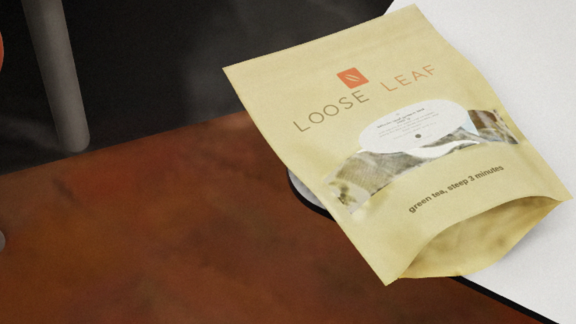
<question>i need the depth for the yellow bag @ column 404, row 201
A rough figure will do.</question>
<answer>86 cm</answer>
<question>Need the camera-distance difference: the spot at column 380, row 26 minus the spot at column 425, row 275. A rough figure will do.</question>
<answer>14 cm</answer>
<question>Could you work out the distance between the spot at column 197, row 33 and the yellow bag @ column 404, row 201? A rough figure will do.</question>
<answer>98 cm</answer>
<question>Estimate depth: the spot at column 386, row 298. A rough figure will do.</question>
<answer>158 cm</answer>
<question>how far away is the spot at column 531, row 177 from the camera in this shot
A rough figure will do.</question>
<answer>88 cm</answer>
